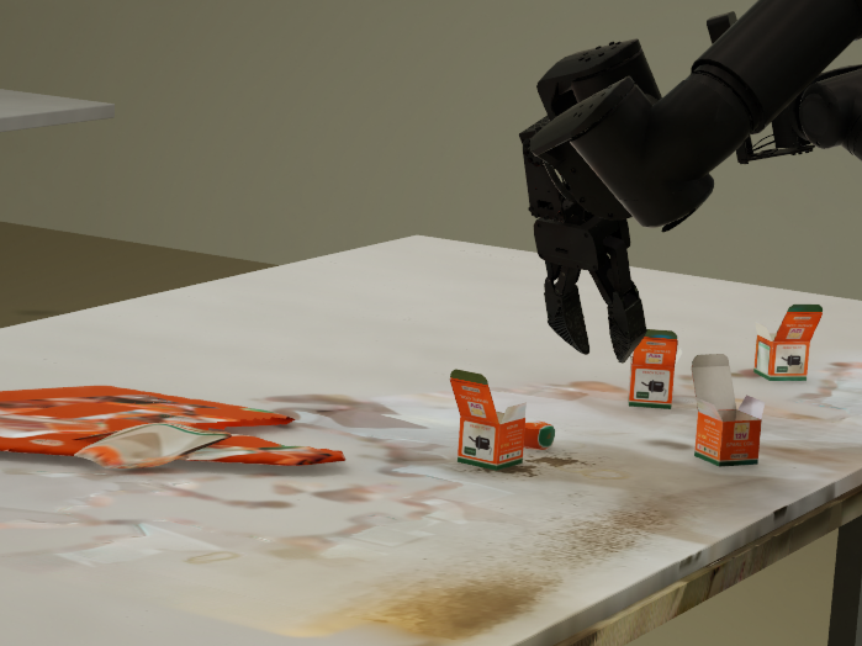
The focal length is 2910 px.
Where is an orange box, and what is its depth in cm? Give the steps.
Pixel: (729, 424)
Edge pixels: (697, 411), (763, 408)
Span in the image = √((763 − 697)² + (411 − 408)²) = 66 px
Physical span ≈ 6.7 cm
Depth = focal length × physical span / span in the image = 2910 × 6.7 / 66 = 295.4 cm
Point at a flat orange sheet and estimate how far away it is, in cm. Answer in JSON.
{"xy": [250, 449], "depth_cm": 287.3}
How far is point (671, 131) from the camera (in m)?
2.503
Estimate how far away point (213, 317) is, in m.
3.613
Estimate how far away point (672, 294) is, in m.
3.990
